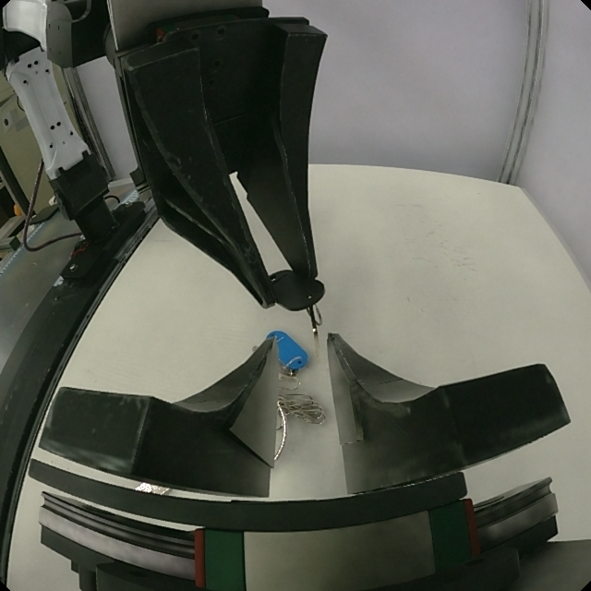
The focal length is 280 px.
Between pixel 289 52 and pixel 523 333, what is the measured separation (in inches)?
12.85

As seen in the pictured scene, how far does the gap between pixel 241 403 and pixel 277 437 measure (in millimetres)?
160

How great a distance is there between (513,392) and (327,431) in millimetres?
203

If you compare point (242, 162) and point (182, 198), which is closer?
point (182, 198)

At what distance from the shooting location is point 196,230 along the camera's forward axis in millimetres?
143

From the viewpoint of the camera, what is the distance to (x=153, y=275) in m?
0.346

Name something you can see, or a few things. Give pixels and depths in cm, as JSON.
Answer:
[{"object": "loose key", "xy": [284, 284], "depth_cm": 15.1}, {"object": "silver keyring", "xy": [299, 410], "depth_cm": 20.7}]

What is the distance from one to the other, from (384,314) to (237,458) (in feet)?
0.773

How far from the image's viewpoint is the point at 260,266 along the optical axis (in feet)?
0.407

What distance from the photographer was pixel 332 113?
0.497m

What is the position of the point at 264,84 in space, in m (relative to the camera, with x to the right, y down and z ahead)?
(-0.013, -0.085, 0.092)

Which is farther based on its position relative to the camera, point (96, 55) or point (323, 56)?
point (323, 56)

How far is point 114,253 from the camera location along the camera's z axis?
1.320 feet

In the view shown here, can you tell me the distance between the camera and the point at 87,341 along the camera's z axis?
0.283 m

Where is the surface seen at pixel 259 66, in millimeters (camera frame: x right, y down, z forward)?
(-15, -94, 88)

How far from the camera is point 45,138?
0.741 feet

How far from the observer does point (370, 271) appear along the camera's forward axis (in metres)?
0.315

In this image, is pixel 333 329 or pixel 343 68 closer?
pixel 333 329
